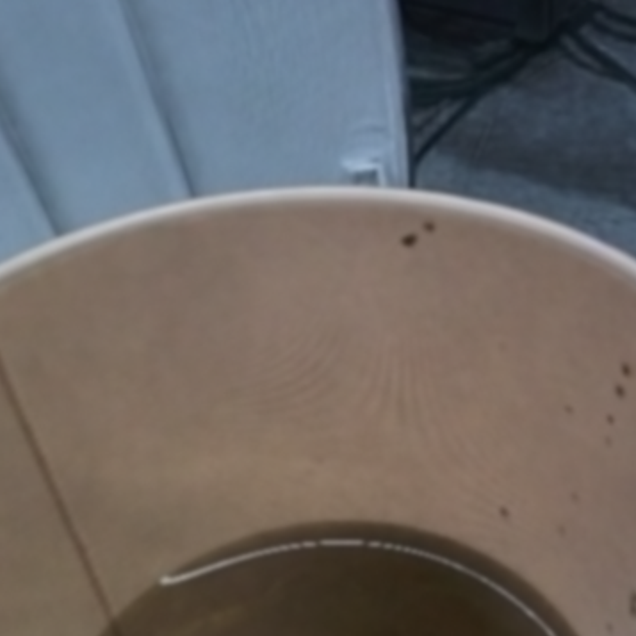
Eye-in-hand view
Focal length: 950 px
Prompt: Is the surface at [601, 360] farther from the camera than the surface at [376, 503], or is it the other way around?
Response: the surface at [376, 503]

Prompt: From the camera, how far is the surface at [456, 401]?
Response: 4.2 inches

Prompt: Estimate the true distance between the surface at [601, 360] and the surface at [357, 166].
Response: 4.9 inches

Prompt: Compute the depth of the surface at [399, 369] in camera coordinates.
Response: 4.3 inches

Prompt: Along the viewing direction, how far away is the surface at [227, 303]?
Response: 4.2 inches

Prompt: Distance from the surface at [376, 503] to the surface at [399, 369]?
Response: 0.8 inches

Prompt: What is the direct line distance between the surface at [91, 335] and the surface at [227, 303]?
Response: 0.6 inches

Prompt: Tell me the distance from the camera to the surface at [357, 166].
Response: 8.1 inches

